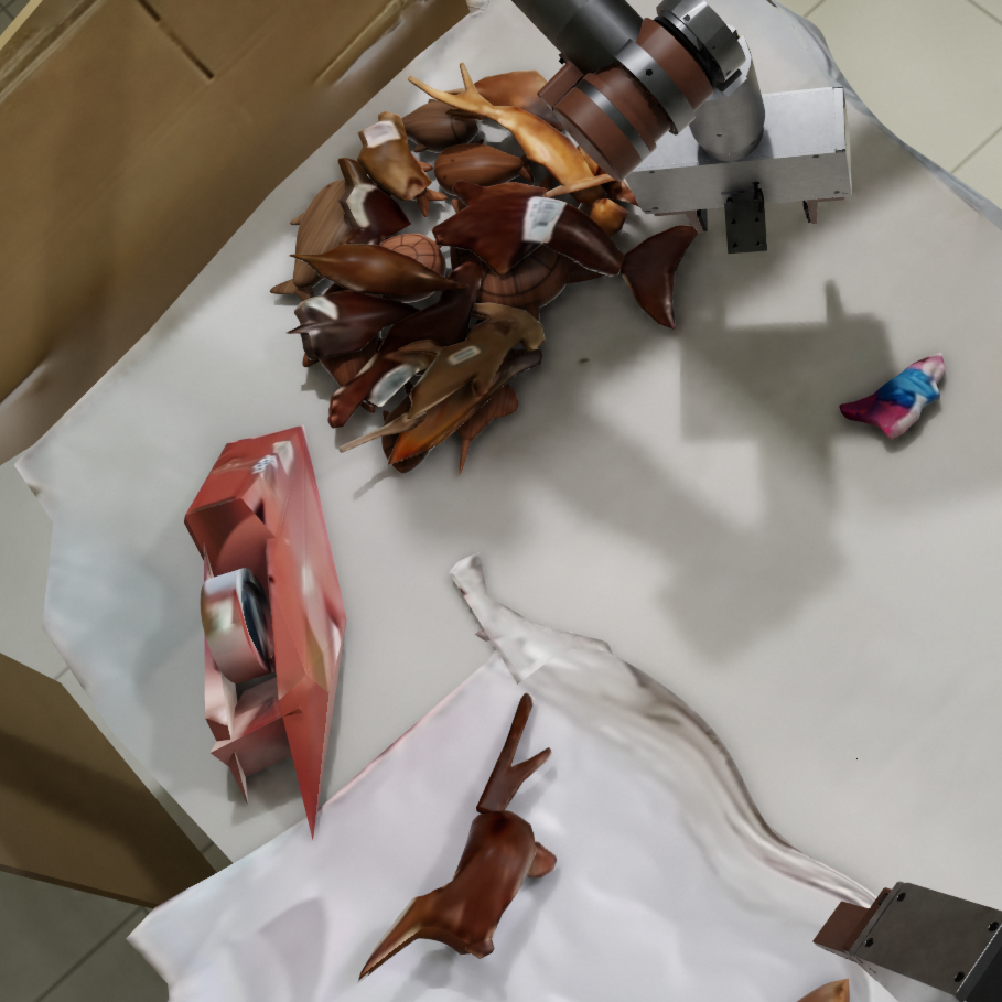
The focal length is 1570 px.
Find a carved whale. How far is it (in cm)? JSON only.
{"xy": [506, 207], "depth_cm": 122.6}
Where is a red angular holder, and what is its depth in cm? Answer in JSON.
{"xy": [232, 515], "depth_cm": 117.2}
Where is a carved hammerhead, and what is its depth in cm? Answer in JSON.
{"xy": [501, 329], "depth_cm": 122.3}
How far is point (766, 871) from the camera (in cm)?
106.3
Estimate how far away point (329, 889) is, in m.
1.124
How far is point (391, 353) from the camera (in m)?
1.229
